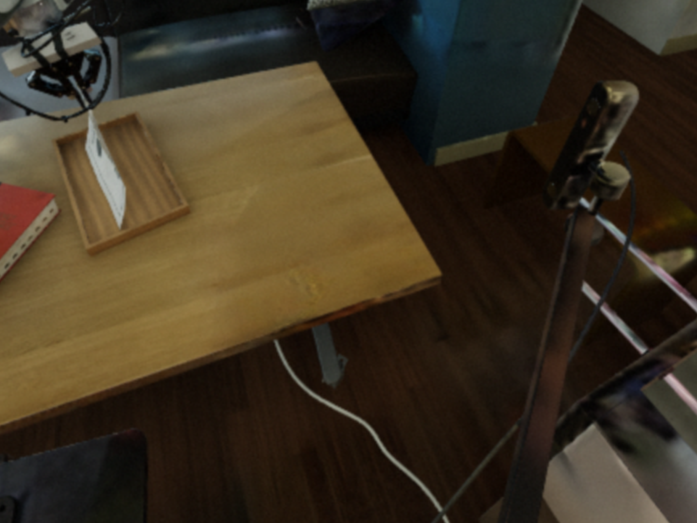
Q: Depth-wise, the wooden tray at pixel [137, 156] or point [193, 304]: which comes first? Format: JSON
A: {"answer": "point [193, 304]"}
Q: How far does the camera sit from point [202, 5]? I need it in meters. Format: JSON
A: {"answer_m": 1.94}
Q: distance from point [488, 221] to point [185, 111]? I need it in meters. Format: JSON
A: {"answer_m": 1.28}
